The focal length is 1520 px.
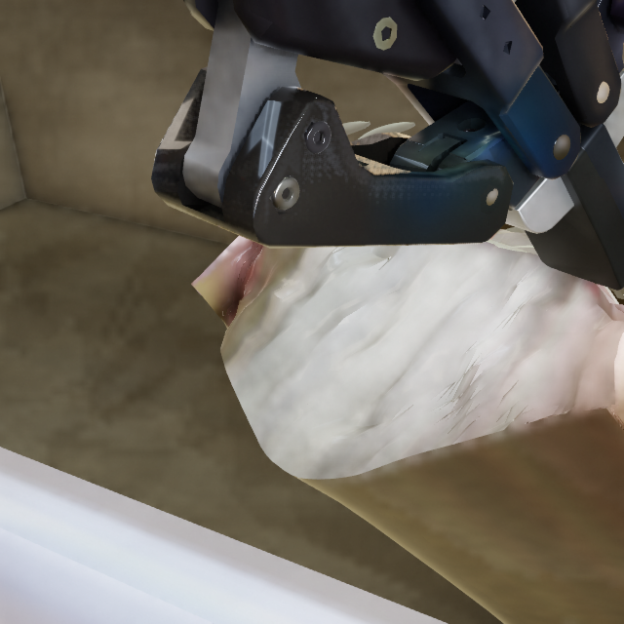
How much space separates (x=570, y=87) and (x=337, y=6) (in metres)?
0.058

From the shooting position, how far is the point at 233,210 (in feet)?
0.758

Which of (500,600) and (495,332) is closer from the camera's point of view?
(495,332)

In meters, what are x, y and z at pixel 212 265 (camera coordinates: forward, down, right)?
(0.409, -0.012, -0.027)

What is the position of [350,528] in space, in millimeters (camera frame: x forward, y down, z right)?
(542, 77, 14)

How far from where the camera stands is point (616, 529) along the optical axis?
0.353 metres

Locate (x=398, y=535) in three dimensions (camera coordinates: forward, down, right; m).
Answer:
(0.386, 0.057, 0.022)

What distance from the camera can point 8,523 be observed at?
7.10 inches

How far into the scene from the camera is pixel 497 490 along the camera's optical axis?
34.8cm

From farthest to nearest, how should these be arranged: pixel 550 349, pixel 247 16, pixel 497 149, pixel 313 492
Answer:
pixel 313 492 > pixel 550 349 > pixel 497 149 > pixel 247 16

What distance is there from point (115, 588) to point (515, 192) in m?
0.133

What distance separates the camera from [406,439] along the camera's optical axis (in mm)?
341

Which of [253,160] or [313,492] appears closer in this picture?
[253,160]

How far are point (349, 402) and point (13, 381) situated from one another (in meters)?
0.358

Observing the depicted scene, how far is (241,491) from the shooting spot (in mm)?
574

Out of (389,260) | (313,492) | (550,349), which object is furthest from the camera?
(313,492)

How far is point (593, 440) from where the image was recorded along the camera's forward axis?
0.326m

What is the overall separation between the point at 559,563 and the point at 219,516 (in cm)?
20.7

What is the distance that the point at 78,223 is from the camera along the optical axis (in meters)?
0.853

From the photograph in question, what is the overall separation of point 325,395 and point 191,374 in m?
0.314

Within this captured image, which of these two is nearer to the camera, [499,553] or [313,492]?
[499,553]

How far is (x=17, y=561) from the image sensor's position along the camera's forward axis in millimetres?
177

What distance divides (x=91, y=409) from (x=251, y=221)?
1.421ft
